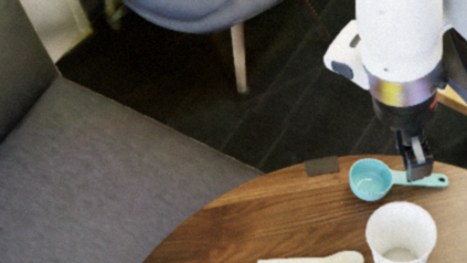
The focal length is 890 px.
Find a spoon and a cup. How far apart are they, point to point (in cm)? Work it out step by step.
Spoon: pixel (345, 259), depth ~ 122.9 cm
Cup: pixel (402, 250), depth ~ 122.4 cm
Gap in the image plane ~ 7.9 cm
Depth gap = 122.9 - 122.4 = 0.5 cm
Straight-line distance = sqrt(gap in the image plane**2 + depth gap**2) = sqrt(7.9**2 + 0.5**2) = 7.9 cm
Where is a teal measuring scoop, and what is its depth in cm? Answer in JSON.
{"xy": [379, 178], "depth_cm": 128.9}
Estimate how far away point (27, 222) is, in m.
2.072
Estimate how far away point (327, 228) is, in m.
1.259
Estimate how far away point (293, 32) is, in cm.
278.6
